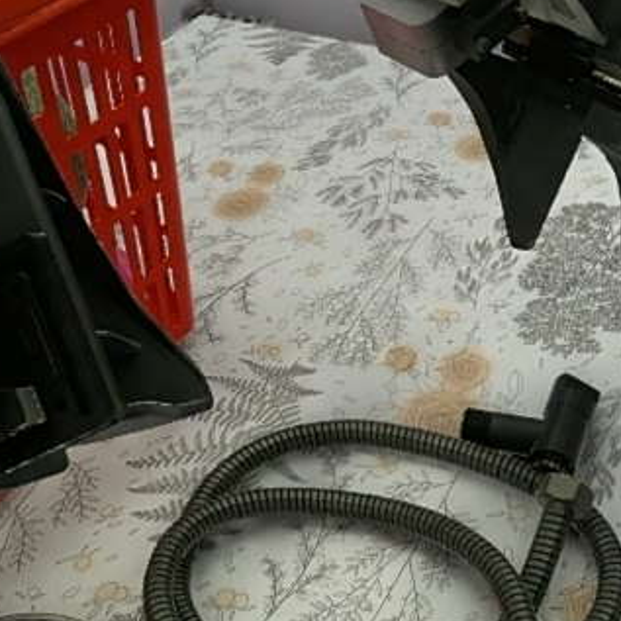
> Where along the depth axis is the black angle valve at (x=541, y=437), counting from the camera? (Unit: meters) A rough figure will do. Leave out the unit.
0.51
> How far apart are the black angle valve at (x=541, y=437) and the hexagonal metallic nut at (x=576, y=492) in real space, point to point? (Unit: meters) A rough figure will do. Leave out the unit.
0.05
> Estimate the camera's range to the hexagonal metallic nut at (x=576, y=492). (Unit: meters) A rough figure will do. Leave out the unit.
0.46
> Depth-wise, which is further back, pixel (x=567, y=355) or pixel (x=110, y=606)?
pixel (x=567, y=355)
